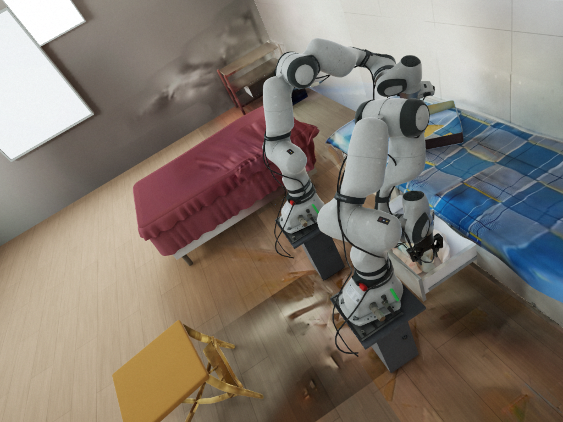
**Question:** How far is the spot at pixel <268, 353> to the spot at pixel <192, 285>?
A: 0.75 meters B: 0.42 meters
**Answer:** A

**Question:** What's the range from the camera to the maroon covered furniture near <220, 189>?
A: 1.09 meters B: 2.10 meters
**Answer:** B

**Question:** Tell me how far into the scene the spot at pixel <335, 148> sits, measured from the camera.
A: 2.69 meters B: 4.56 meters
**Answer:** A

**Question:** The wooden stool near <174, 365> — depth?
A: 1.39 meters B: 2.41 meters C: 4.17 meters D: 0.81 meters
**Answer:** A

**Question:** Is the spot at pixel <547, 204> or the spot at pixel <192, 285> the nearer one?
A: the spot at pixel <547, 204> B: the spot at pixel <192, 285>
**Answer:** A

**Question:** I'd like the distance from the camera to the spot at pixel <268, 353>.
A: 2.40 meters B: 3.38 meters C: 1.70 meters
**Answer:** C

**Question:** how far is it the maroon covered furniture near <220, 189> to the wooden stool near <174, 365>
A: 1.01 meters B: 3.96 meters C: 2.00 meters
**Answer:** A

**Question:** In this picture, how far from the camera is the spot at pixel <204, 412>?
A: 1.62 meters B: 3.28 meters C: 13.51 meters D: 6.66 meters
**Answer:** A

